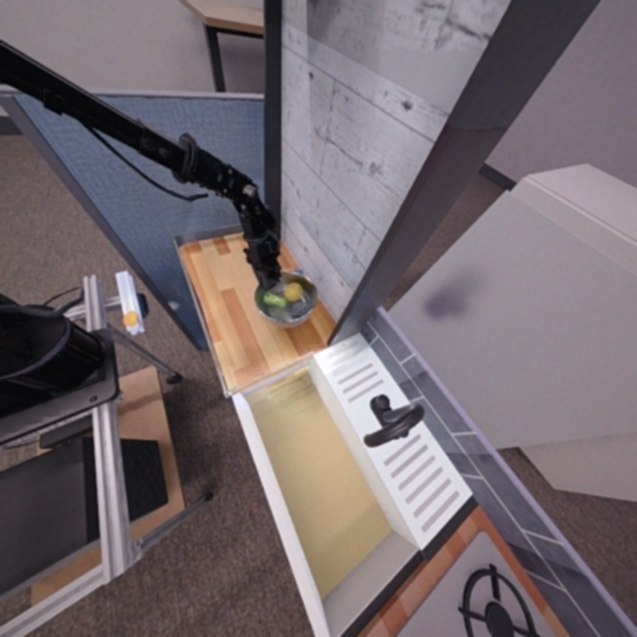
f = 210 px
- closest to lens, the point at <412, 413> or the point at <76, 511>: the point at <412, 413>
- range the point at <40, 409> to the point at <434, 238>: 2.01 m
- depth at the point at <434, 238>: 1.64 m
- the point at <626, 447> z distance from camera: 0.59 m
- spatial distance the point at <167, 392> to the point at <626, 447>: 1.47 m
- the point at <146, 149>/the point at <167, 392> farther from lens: the point at <167, 392>
